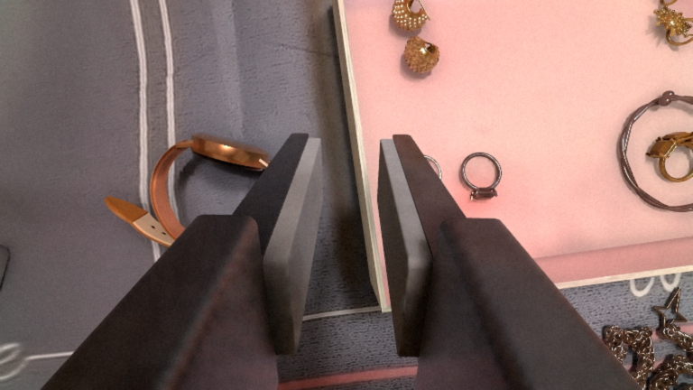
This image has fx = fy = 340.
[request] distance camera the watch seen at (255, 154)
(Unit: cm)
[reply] 15.2
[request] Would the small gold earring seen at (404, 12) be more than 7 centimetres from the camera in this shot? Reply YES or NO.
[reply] YES
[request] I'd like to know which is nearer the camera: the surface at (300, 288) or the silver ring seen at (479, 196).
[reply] surface at (300, 288)
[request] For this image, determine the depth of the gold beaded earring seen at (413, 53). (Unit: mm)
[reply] 159
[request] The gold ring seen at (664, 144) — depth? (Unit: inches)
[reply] 6.4
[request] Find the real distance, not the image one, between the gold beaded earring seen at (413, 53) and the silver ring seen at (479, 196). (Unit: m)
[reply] 0.074
